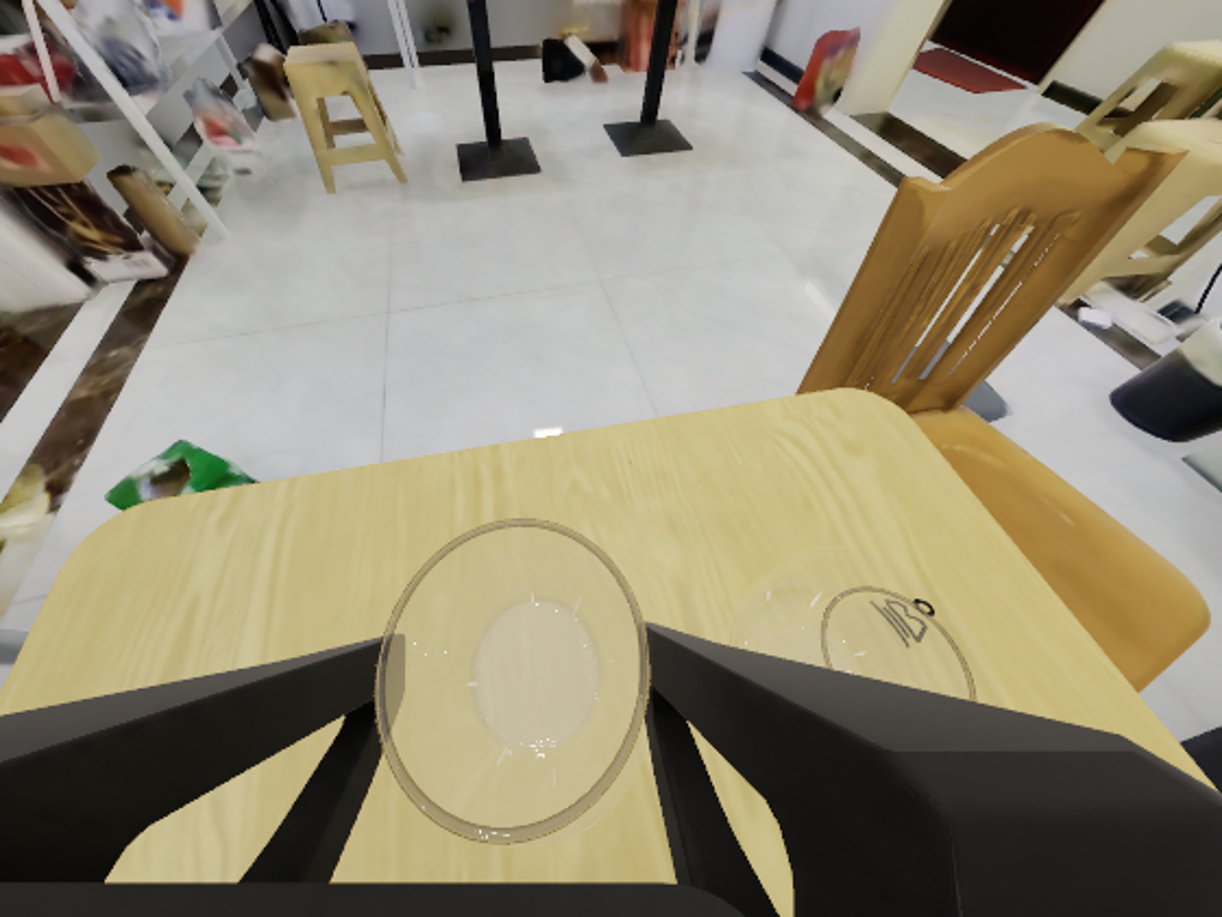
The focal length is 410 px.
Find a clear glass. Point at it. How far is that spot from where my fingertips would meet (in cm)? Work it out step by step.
Where the fingertips would meet: at (520, 663), depth ≈ 9.3 cm
Clear glass: at (506, 613), depth ≈ 14.6 cm
Forward = object depth − fingertip depth = 14.6 − 9.3 = 5.3 cm
Right of the fingertips ≈ -1.2 cm
Down from the fingertips ≈ 1.7 cm
Total distance = √(forward² + right² + down²) = √(5.3² + (-1.2)² + 1.7²) = 5.7 cm
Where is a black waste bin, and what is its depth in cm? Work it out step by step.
Position in the image: (1181, 382)
Opposite edges: (1181, 344), (1212, 433)
Size in pixels = √((1212 − 1181)² + (433 − 344)²) = 94 px
Real size ≈ 26.3 cm
Distance from the camera = focal length × real size / size in pixels = 410 × 26.3 / 94 = 114.7 cm
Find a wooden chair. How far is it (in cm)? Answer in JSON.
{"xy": [1133, 600], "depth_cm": 55.5}
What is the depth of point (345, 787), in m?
0.07
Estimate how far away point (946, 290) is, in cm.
55.1
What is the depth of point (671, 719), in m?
0.08
